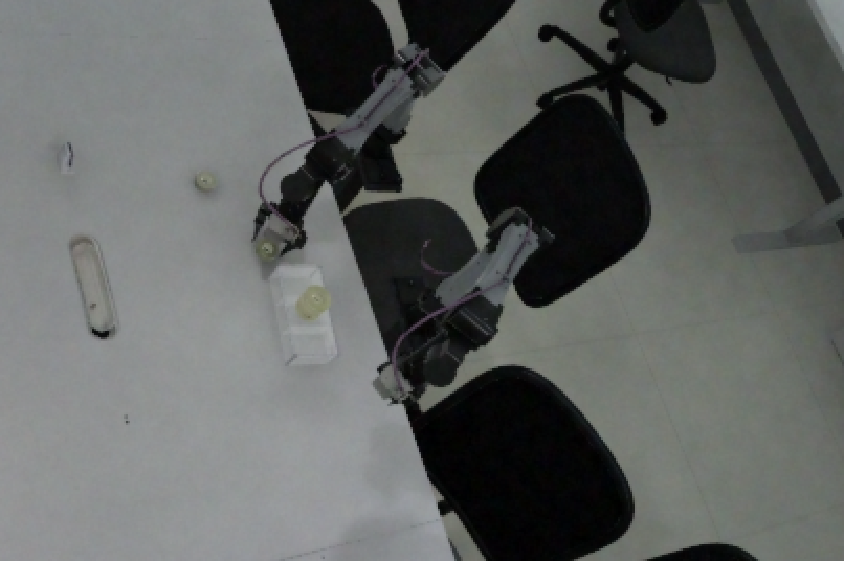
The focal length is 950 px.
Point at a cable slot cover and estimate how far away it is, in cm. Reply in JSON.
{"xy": [95, 277], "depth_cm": 190.6}
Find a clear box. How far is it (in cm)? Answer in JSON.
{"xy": [285, 352], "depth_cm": 197.8}
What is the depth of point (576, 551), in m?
2.066
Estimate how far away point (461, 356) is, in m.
1.628
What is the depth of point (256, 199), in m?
2.114
